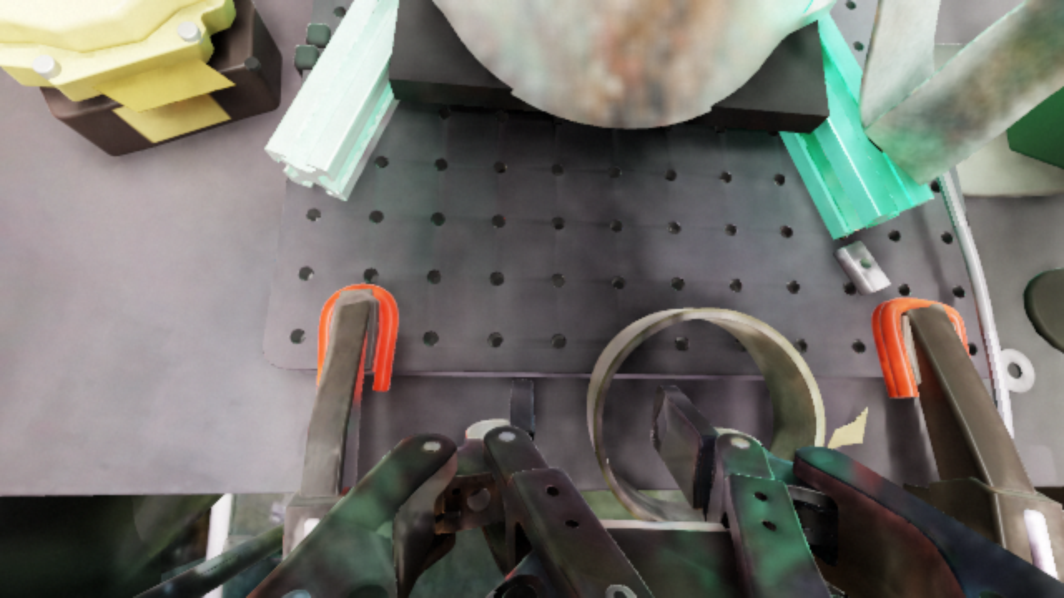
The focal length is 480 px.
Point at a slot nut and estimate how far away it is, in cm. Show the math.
Pixel: (850, 256)
Endpoints: (845, 246), (876, 290)
Size in pixels = √((876 - 845)² + (290 - 246)²) = 54 px
True size ≈ 2.2 cm
Depth = focal length · true size / size in pixels = 480 · 2.2 / 54 = 19.6 cm
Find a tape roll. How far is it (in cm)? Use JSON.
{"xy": [793, 422], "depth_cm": 17.9}
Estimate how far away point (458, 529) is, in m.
0.117
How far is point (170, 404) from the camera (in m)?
0.185
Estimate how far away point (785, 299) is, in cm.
20.2
